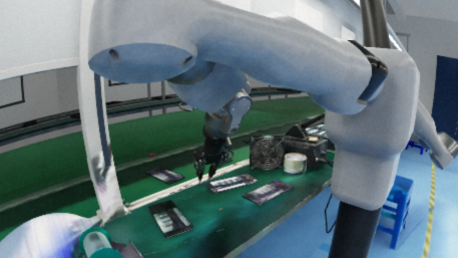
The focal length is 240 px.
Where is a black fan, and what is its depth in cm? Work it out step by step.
Pixel: (272, 155)
Edge pixels: (249, 152), (284, 152)
Apparent size = 284 - 249 = 35 px
Actual size ≈ 13.3 cm
Distance = focal length · actual size / apparent size = 240 · 13.3 / 35 = 91.2 cm
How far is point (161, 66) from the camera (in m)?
0.15
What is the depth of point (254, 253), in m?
1.54
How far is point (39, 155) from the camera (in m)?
1.00
